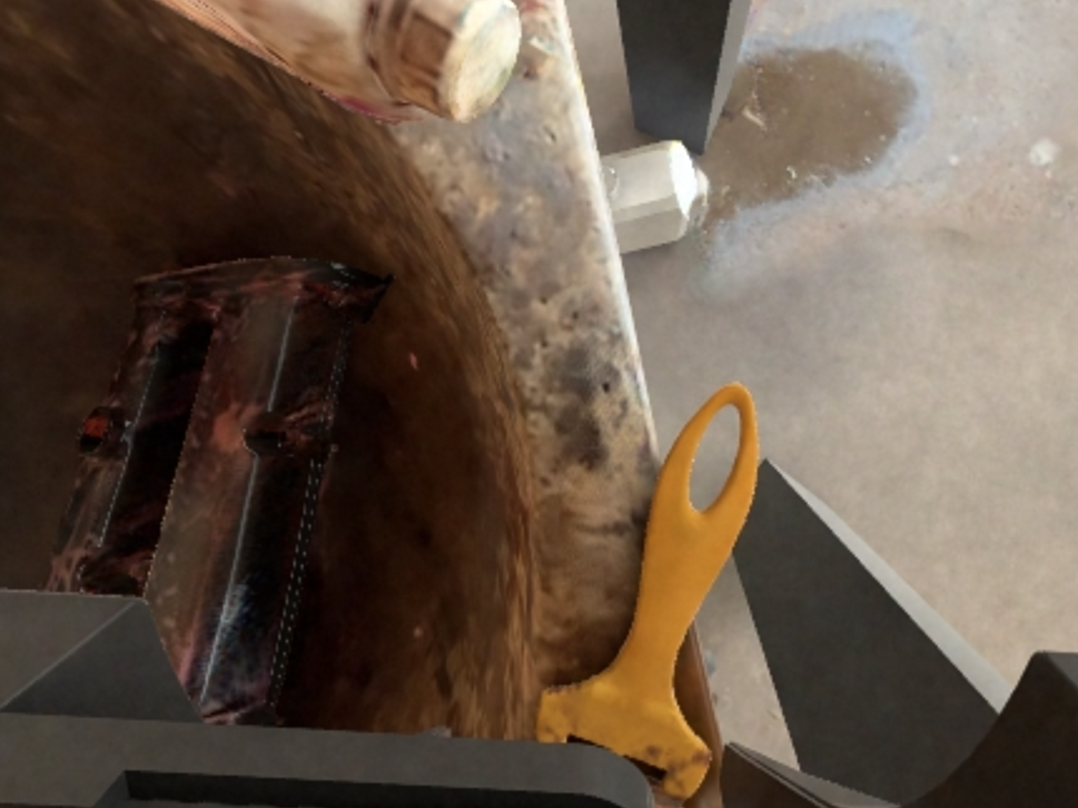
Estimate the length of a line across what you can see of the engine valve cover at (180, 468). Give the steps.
Physical size ≈ 17.4 cm
Edge pixels: (75, 443), (318, 503)
Apparent size = sqrt((318 - 75)^2 + (503 - 443)^2) = 250 px
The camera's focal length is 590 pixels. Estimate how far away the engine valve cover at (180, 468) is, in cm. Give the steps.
Depth = focal length * physical size / apparent size = 590 * 17.4 / 250 = 41.1 cm
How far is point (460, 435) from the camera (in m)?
0.470
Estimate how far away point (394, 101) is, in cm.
20.9
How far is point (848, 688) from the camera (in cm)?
45.8
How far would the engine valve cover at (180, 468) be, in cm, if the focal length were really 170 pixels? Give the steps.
Depth = focal length * physical size / apparent size = 170 * 17.4 / 250 = 11.8 cm
